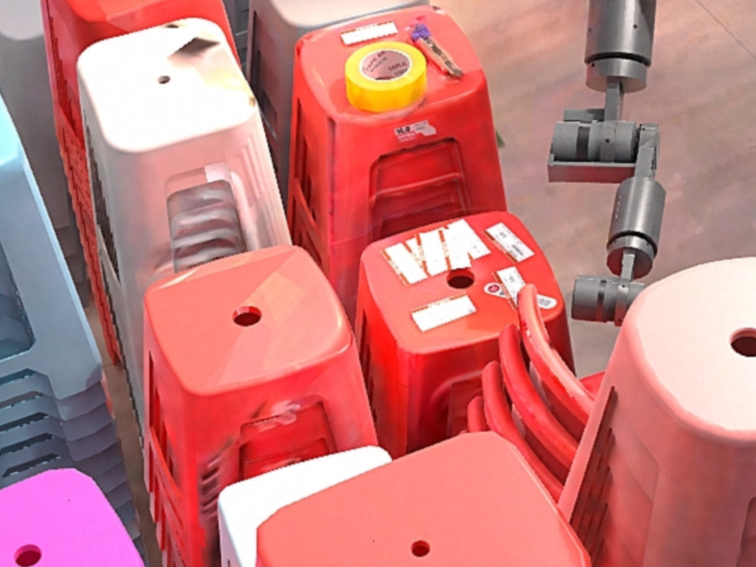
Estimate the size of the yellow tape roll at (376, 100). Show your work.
Actual span ≈ 13.1 cm
Edge pixels: (345, 79), (426, 79)
Span in the image = 426 - 345 = 81 px
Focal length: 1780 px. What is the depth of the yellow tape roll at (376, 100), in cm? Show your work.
Distance = focal length * actual span / span in the image = 1780 * 13.1 / 81 = 287.9 cm
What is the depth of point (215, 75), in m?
2.829
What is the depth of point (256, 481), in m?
2.600
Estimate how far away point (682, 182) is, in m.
4.106
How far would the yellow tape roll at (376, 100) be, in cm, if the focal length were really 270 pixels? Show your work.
Distance = focal length * actual span / span in the image = 270 * 13.1 / 81 = 43.7 cm
